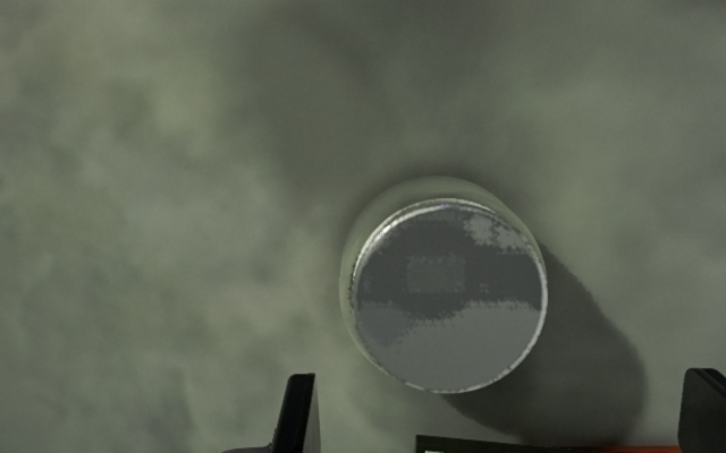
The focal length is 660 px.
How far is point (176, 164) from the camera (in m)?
0.264
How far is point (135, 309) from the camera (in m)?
0.278
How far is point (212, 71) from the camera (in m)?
0.255
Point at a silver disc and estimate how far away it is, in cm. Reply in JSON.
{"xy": [477, 325], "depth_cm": 21.3}
